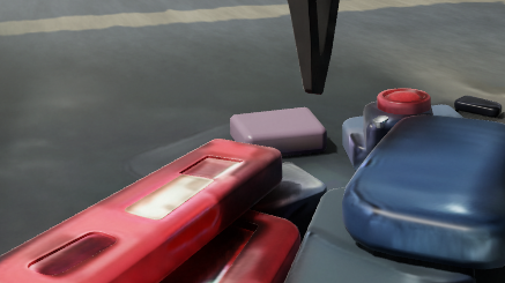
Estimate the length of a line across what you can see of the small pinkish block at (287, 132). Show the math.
Physical size ≈ 4.9 cm
Edges: (232, 138), (325, 128)
Apparent size = √((325 - 232)² + (138 - 128)²) = 94 px
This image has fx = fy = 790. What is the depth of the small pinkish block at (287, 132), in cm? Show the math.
Depth = focal length · physical size / apparent size = 790 · 4.9 / 94 = 41.2 cm
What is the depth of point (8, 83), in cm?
52.9
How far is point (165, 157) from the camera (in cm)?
39.2
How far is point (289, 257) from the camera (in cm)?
25.1
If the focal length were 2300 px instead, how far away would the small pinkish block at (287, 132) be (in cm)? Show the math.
Depth = focal length · physical size / apparent size = 2300 · 4.9 / 94 = 119.9 cm
